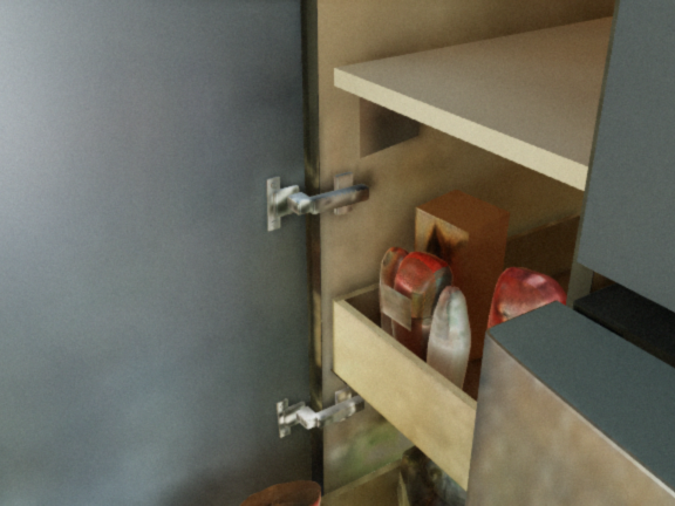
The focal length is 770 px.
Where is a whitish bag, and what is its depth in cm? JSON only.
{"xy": [454, 339], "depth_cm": 80.7}
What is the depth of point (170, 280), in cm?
82.5
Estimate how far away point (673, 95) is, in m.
0.44
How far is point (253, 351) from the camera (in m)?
0.93
